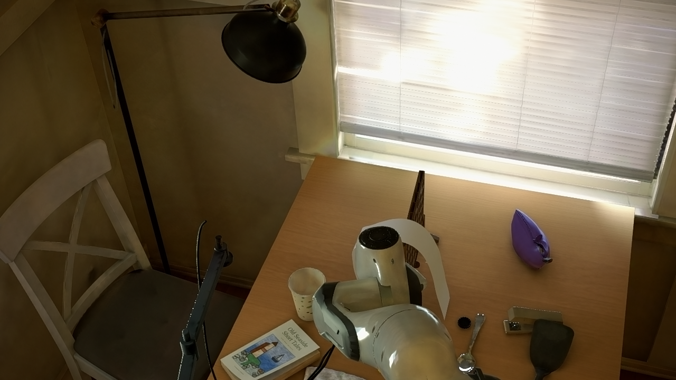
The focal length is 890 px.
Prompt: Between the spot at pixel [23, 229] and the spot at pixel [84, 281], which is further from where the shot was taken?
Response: The spot at pixel [84, 281]

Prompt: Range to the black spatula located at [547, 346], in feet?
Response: 6.7 feet

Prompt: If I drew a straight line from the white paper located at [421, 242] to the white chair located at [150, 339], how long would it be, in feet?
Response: 2.9 feet

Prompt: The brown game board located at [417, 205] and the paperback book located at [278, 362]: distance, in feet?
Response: 1.6 feet

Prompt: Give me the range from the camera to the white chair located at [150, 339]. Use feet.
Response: 8.0 feet

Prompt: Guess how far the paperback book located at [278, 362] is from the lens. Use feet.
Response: 6.6 feet

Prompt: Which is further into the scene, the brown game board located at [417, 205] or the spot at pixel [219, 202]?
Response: The spot at pixel [219, 202]

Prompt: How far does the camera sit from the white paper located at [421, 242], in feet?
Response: 6.6 feet

